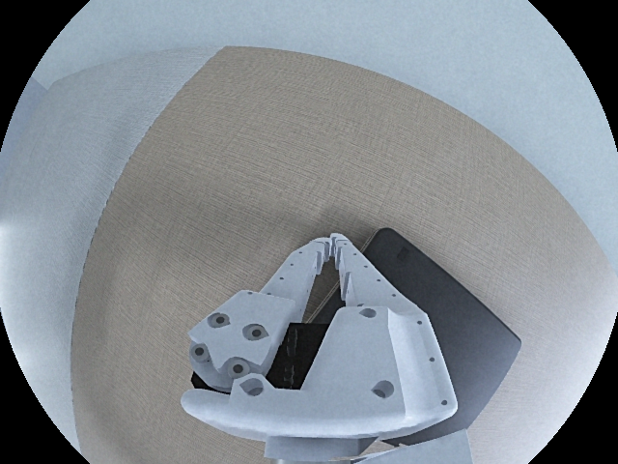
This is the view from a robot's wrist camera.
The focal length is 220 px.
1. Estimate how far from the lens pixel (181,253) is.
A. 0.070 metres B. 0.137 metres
B
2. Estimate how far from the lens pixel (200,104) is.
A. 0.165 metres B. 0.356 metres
A
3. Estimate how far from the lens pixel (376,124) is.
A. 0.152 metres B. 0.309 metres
A
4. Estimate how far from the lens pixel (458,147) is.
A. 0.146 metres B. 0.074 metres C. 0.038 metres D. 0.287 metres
A
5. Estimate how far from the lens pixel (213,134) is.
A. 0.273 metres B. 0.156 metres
B
